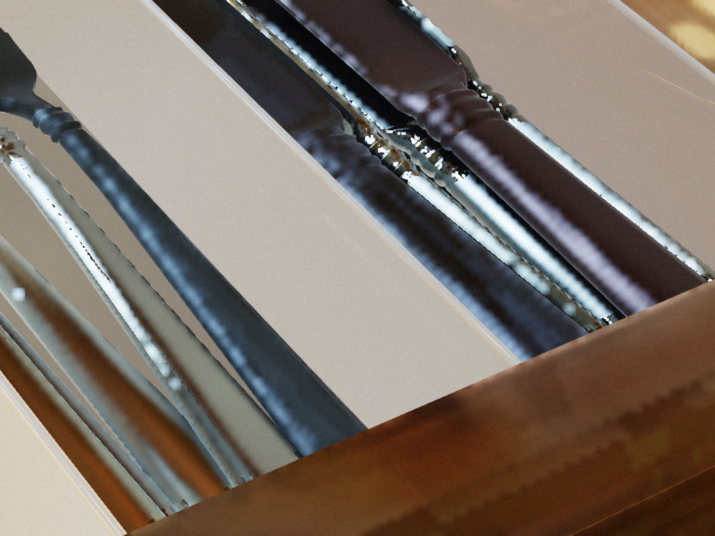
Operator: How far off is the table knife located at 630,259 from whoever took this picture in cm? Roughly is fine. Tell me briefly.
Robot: Somewhere near 40 centimeters.
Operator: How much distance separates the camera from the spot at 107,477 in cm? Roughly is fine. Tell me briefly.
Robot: Close to 37 centimeters.
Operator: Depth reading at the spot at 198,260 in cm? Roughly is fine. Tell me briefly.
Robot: Its depth is about 41 centimeters.
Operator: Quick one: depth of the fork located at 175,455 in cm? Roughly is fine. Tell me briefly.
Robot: Close to 38 centimeters.
